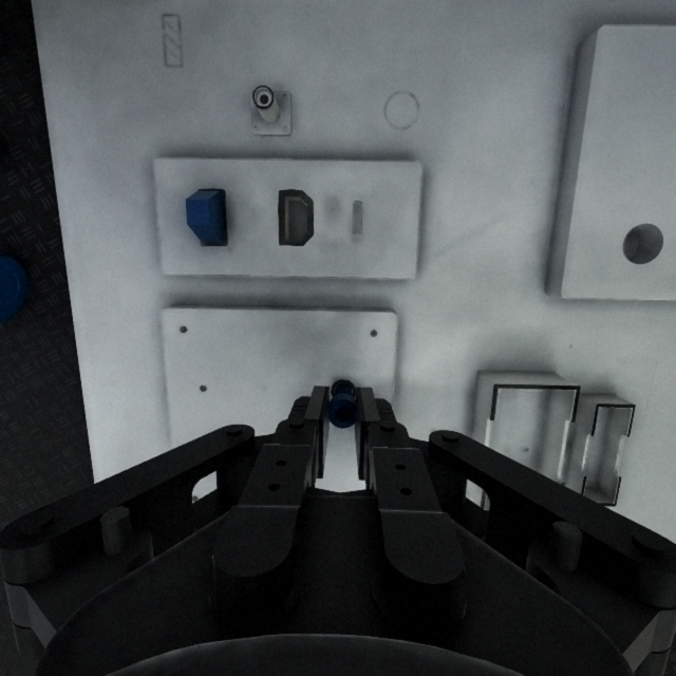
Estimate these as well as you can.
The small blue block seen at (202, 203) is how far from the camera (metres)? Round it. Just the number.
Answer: 0.14
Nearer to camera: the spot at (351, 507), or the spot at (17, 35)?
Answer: spot at (351, 507)
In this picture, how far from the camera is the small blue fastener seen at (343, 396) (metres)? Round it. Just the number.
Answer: 0.15
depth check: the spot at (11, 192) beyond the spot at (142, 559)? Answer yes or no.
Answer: Yes
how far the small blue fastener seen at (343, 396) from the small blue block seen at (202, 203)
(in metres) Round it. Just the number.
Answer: 0.10
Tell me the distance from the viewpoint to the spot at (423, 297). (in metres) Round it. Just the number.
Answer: 0.18
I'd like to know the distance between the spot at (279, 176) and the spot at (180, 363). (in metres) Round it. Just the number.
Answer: 0.10
